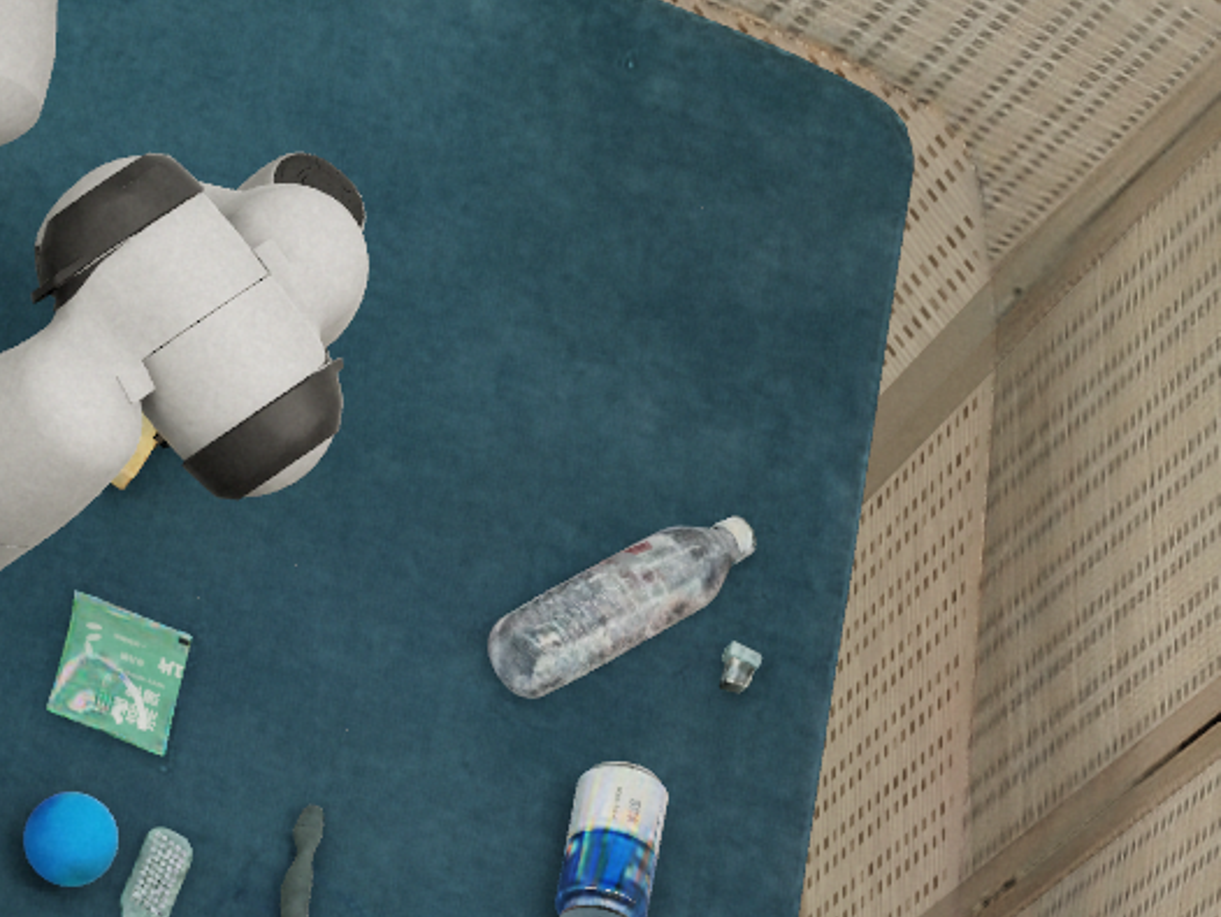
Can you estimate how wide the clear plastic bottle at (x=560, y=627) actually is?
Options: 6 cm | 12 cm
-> 6 cm
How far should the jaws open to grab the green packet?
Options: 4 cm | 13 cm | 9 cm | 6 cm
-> 9 cm
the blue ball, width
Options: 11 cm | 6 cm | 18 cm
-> 6 cm
